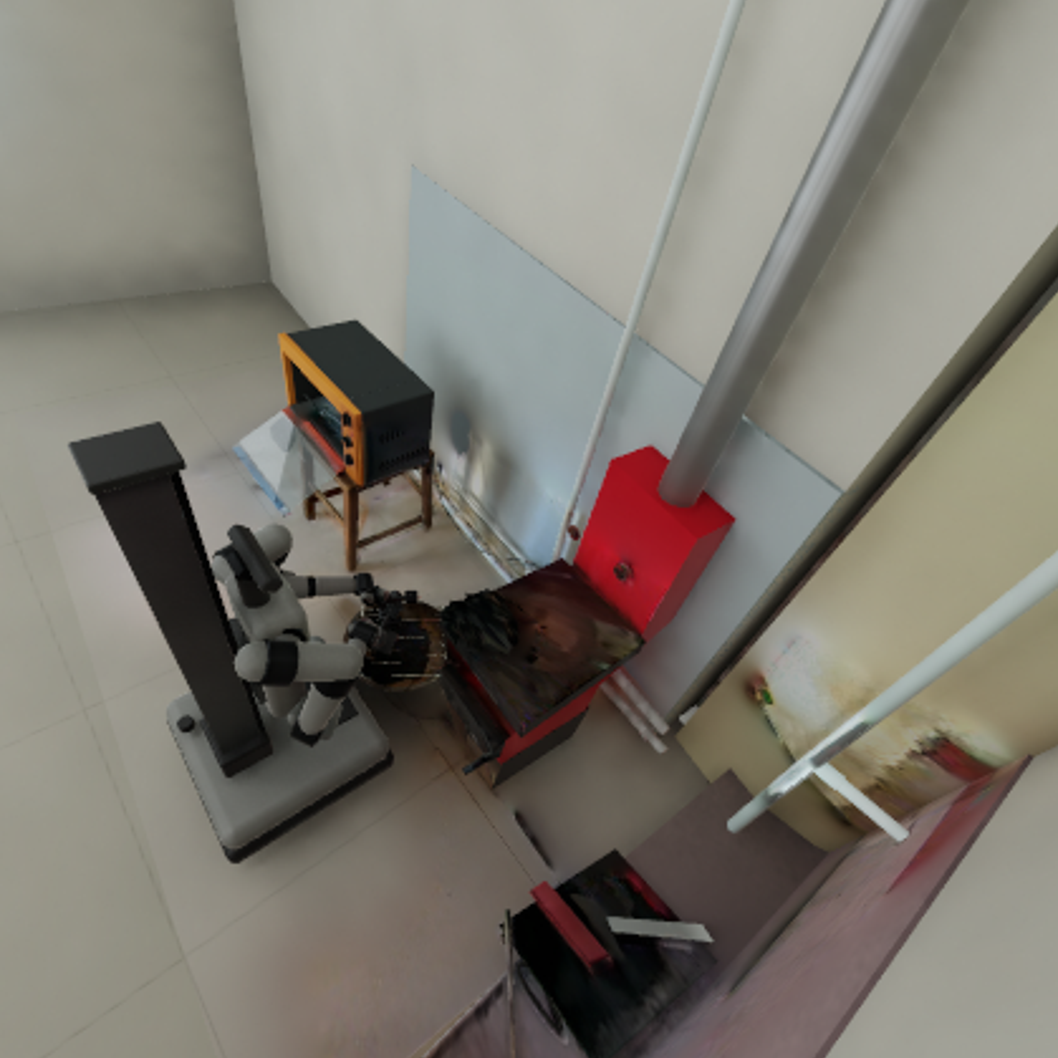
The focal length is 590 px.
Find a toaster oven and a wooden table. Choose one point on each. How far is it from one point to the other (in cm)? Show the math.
Toaster oven: at (324, 415), depth: about 211.4 cm
Wooden table: at (349, 486), depth: about 199.8 cm
Difference in the image plane: about 29.5 cm
Depth difference = 211.4 - 199.8 = 11.6 cm
Total distance = sqrt(difference in the image plane^2 + depth difference^2) = sqrt(29.5^2 + 11.6^2) = 31.7 cm
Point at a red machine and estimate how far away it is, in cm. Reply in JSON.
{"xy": [647, 561], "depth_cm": 151.2}
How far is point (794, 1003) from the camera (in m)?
1.014
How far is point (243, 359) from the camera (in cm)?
310.7
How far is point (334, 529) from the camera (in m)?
2.452
